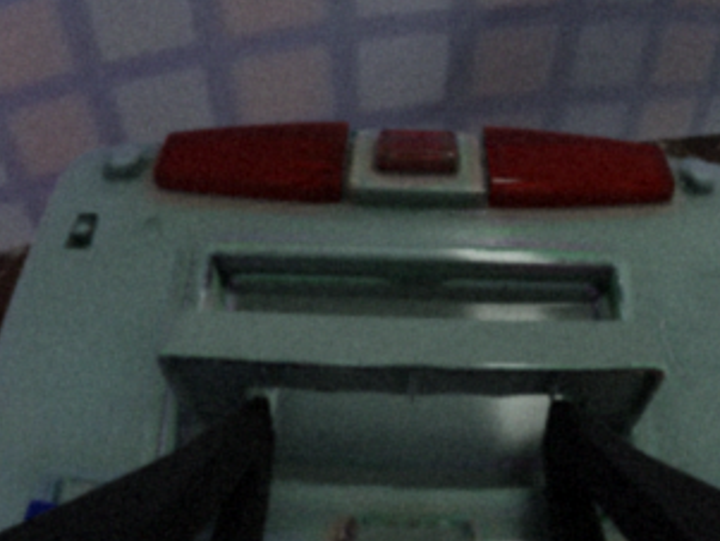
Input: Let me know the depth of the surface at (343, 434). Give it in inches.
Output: 5.3
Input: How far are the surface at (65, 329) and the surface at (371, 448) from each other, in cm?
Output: 8.6
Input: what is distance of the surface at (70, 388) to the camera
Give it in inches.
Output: 5.1
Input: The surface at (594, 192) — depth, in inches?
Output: 5.5
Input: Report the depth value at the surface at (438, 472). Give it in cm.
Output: 12.8
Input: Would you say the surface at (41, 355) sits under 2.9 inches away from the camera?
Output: No.
